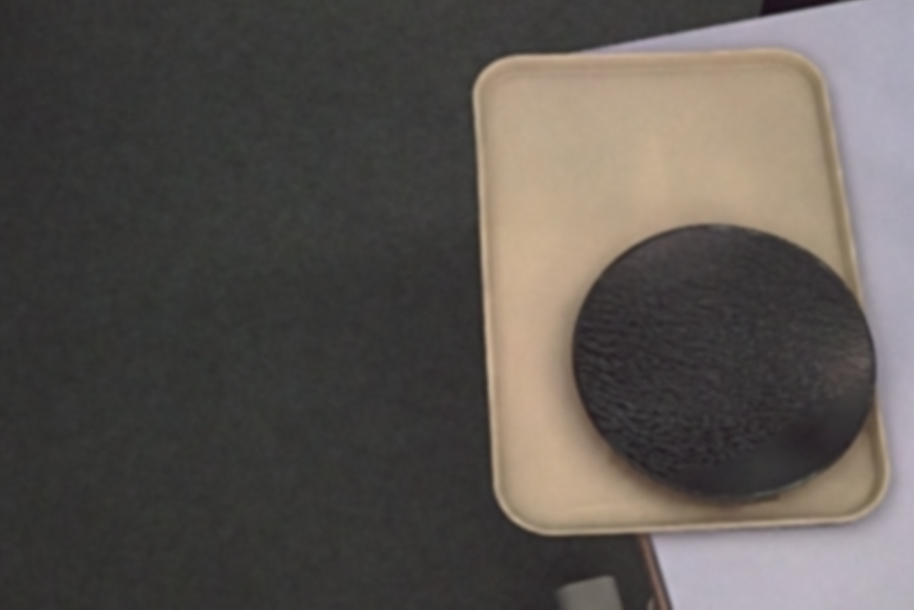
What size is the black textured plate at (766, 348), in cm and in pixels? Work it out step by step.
True span ≈ 20.7 cm
Opposite edges: (588, 293), (861, 430)
Span in pixels = sqrt((861 - 588)^2 + (430 - 293)^2) = 305 px
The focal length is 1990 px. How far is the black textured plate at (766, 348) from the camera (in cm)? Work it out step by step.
Depth = focal length * true span / span in pixels = 1990 * 20.7 / 305 = 135.1 cm
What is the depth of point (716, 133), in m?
1.485
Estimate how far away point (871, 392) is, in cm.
134.7
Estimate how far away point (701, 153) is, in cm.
147.4
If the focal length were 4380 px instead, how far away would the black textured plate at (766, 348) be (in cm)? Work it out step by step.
Depth = focal length * true span / span in pixels = 4380 * 20.7 / 305 = 297.3 cm
